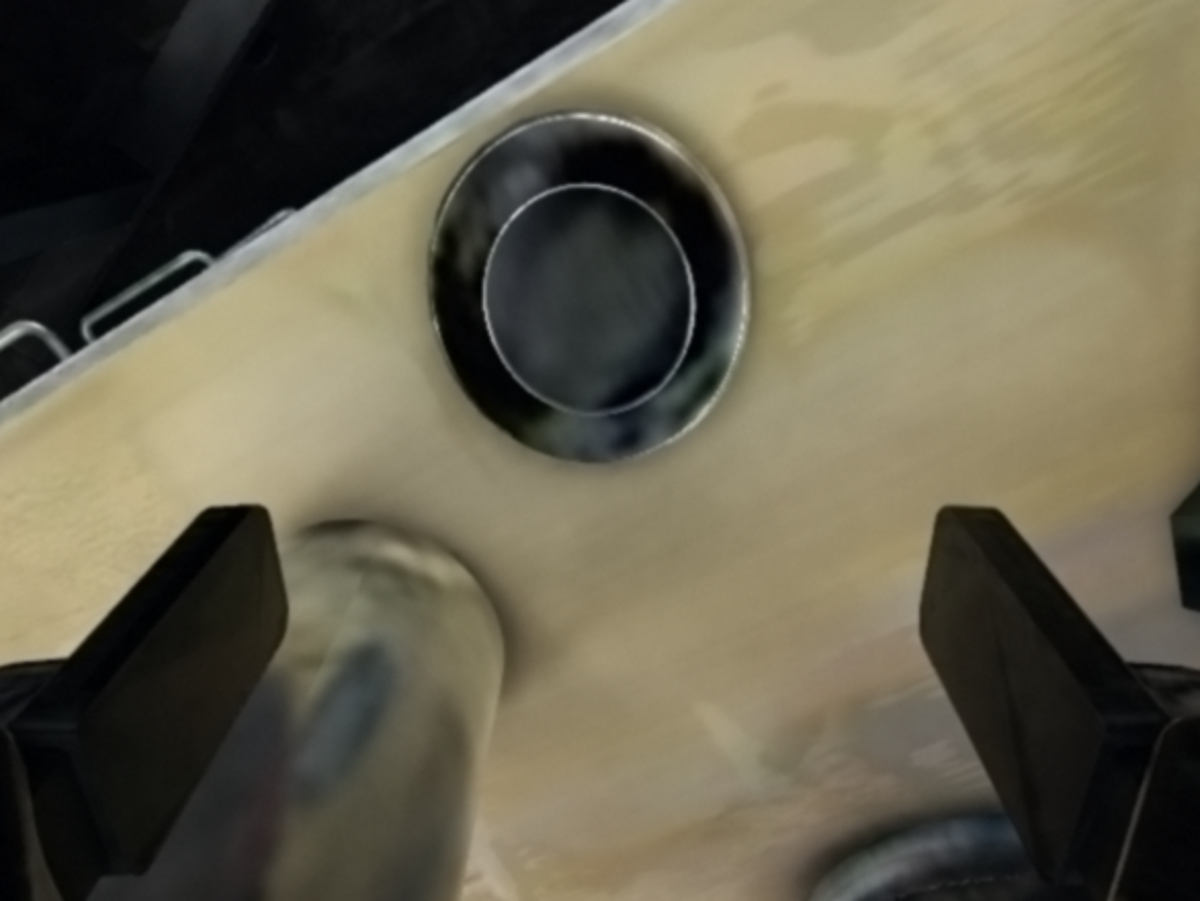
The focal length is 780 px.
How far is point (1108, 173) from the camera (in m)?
0.194
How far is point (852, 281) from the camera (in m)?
0.205
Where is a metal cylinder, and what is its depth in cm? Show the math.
Location: (588, 357)
Endpoints: (587, 106), (587, 464)
Size in pixels = 464 − 106 = 358 px
Real size ≈ 9.4 cm
Distance from the camera = focal length × real size / size in pixels = 780 × 9.4 / 358 = 20.5 cm
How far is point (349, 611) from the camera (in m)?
0.196
